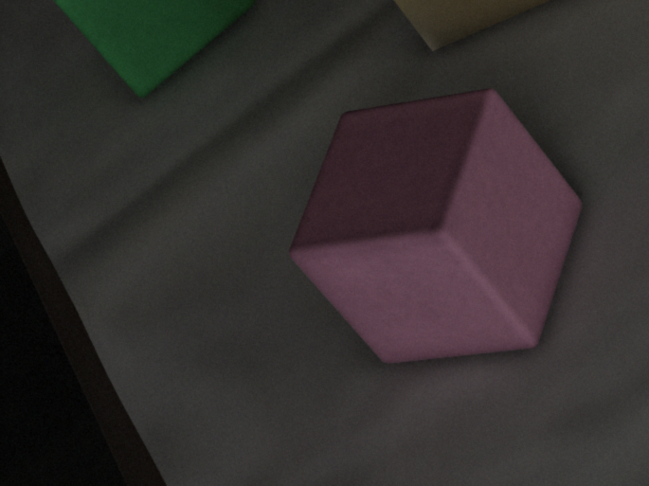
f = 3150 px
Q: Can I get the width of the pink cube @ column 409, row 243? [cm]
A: Around 10.0 centimeters.
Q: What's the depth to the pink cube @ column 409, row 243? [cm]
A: Around 99.6 centimeters.
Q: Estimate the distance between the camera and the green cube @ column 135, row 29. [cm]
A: Around 121.9 centimeters.
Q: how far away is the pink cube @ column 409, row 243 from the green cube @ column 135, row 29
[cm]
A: Around 26.1 centimeters.
